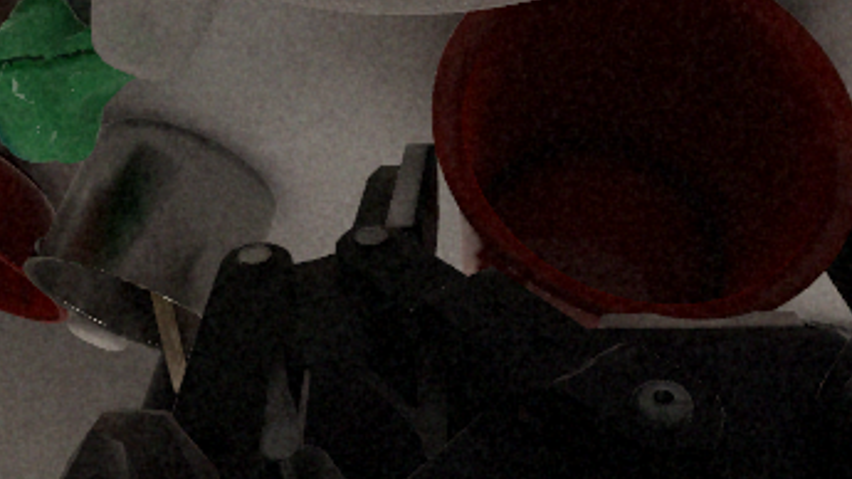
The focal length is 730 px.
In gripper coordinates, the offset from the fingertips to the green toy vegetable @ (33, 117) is 17.0cm left, 0.2cm up and 2.2cm forward.
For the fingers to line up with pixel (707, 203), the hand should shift 3.6cm right.
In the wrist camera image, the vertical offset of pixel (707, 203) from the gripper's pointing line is 3.0cm down.
